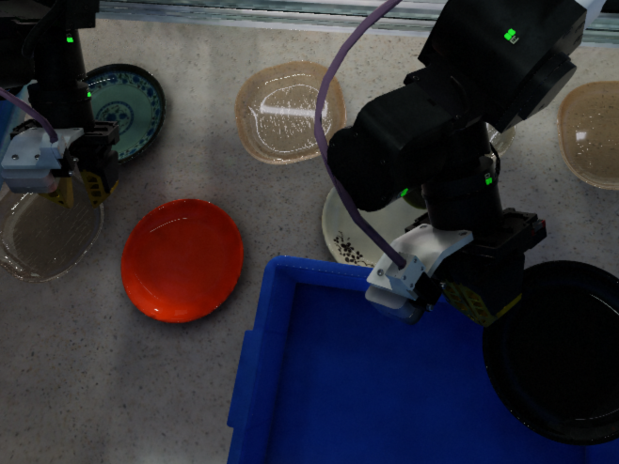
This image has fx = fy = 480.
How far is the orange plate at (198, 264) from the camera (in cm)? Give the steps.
Real span ≈ 15.1 cm
Edges: (182, 199), (182, 322)
Span in the image = 322 - 199 = 123 px
Depth = focal length · real span / span in the image = 480 · 15.1 / 123 = 58.9 cm
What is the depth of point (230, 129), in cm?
63.9
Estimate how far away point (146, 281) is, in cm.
58.5
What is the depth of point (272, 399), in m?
0.522
